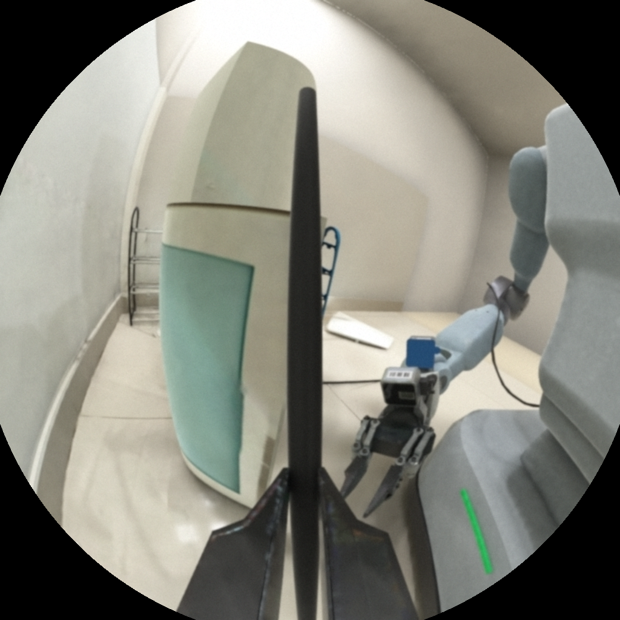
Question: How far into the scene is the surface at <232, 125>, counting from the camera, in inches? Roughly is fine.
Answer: 13 in

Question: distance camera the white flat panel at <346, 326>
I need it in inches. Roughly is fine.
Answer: 56 in

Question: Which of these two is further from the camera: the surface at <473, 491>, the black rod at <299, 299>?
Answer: The surface at <473, 491>

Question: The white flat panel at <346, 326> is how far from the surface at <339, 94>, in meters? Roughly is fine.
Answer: 1.63 m

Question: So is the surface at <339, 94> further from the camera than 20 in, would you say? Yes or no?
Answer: Yes

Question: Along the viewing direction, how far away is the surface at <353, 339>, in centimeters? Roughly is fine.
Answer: 124 cm

